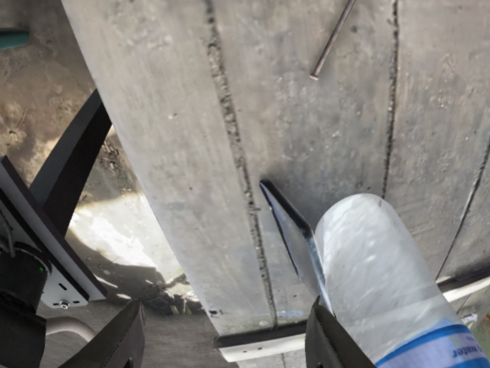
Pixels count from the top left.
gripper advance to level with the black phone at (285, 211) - 13 centimetres.
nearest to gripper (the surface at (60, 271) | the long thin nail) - The long thin nail.
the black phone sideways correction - Right by 4 centimetres.
